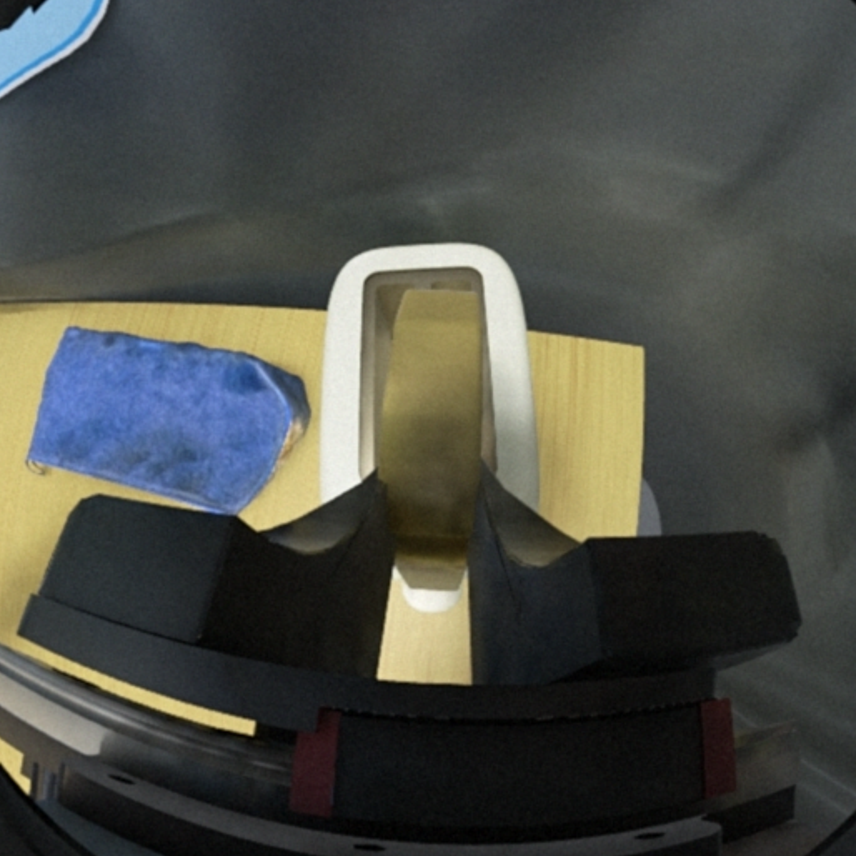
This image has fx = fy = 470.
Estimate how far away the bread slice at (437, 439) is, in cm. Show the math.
True size: about 2.5 cm
Opposite edges: (380, 438), (481, 441)
Size in pixels = sqrt((481 - 380)^2 + (441 - 438)^2) = 101 px
Depth = focal length * true size / size in pixels = 470 * 2.5 / 101 = 11.6 cm
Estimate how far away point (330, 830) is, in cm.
2.4
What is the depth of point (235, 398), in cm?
42.9
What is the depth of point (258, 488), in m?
0.435
